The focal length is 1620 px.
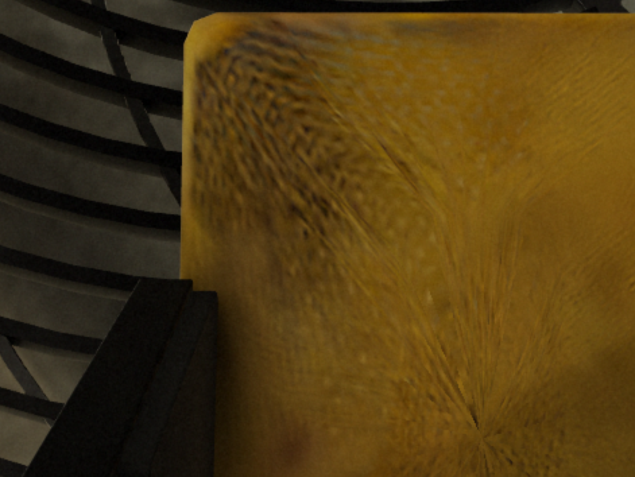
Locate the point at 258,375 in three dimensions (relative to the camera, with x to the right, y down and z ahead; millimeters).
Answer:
(-7, 16, 192)

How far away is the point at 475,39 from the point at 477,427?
0.048m

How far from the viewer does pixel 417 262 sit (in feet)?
0.636

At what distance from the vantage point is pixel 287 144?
0.197 meters

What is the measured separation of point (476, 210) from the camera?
7.67 inches

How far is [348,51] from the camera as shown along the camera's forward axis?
199mm

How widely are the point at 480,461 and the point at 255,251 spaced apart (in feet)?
0.121

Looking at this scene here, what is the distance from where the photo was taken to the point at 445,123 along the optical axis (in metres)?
0.197

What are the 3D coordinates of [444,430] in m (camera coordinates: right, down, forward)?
(0.015, 0.023, 0.190)

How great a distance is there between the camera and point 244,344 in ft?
0.633

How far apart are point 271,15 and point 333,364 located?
44mm

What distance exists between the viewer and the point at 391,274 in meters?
0.194

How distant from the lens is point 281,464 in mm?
190

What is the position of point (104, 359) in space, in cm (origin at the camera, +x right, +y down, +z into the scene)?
(-2.2, 1.3, 17.3)

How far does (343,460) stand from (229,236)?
0.030 metres

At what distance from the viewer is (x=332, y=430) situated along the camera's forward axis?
0.191 meters
